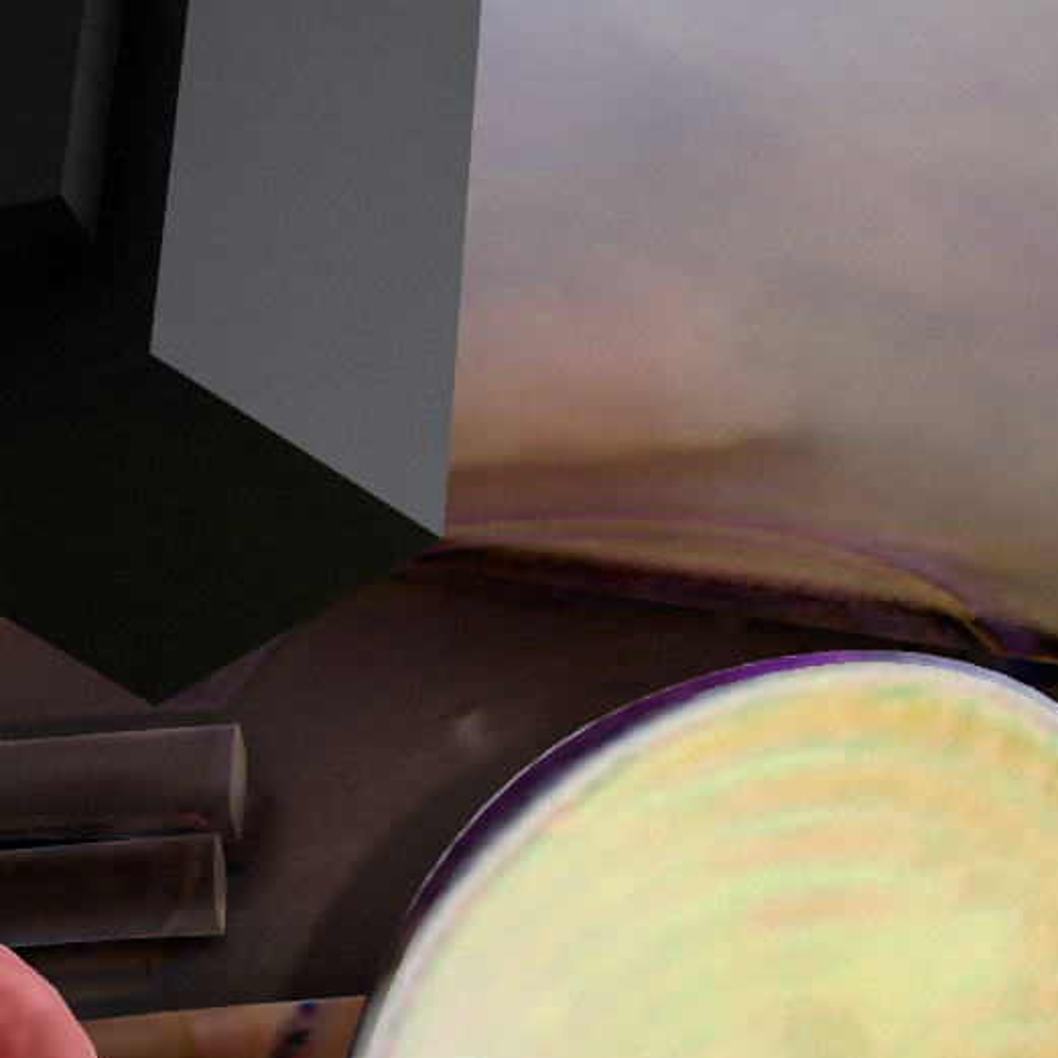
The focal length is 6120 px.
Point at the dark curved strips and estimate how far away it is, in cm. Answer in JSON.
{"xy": [130, 882], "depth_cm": 62.4}
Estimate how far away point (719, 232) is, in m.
0.587
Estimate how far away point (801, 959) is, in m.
0.586
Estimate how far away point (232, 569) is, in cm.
34.5
